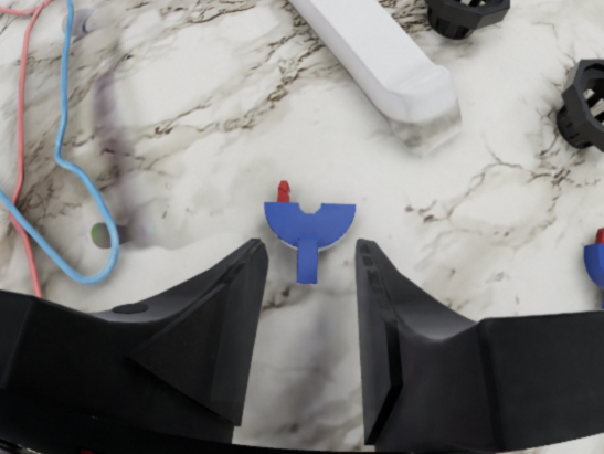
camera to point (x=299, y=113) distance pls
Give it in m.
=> It's 0.185 meters away.
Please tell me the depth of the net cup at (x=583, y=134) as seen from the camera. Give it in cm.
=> Looks like 14.9 centimeters.
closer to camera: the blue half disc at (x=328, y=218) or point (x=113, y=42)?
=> the blue half disc at (x=328, y=218)
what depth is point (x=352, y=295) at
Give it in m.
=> Roughly 0.169 meters.
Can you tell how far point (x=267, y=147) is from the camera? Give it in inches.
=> I'd say 7.2 inches.
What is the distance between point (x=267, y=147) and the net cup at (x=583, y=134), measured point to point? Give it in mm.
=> Straight line: 152 millimeters.
